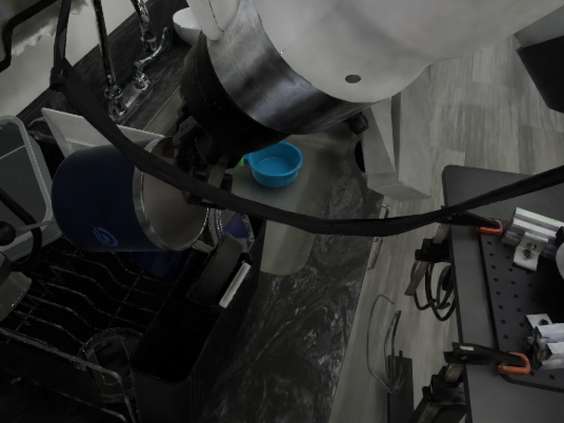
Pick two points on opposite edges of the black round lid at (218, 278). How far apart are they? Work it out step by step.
True size ≈ 7.6 cm
Edge pixels: (202, 306), (241, 242)
Apparent size = √((241 − 202)² + (306 − 242)²) = 75 px
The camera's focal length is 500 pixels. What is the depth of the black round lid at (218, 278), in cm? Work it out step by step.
Depth = focal length × true size / apparent size = 500 × 7.6 / 75 = 50.7 cm
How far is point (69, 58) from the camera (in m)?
0.94
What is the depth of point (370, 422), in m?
1.47
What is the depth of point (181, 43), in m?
1.23
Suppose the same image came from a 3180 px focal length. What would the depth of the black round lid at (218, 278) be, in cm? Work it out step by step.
Depth = focal length × true size / apparent size = 3180 × 7.6 / 75 = 322.2 cm
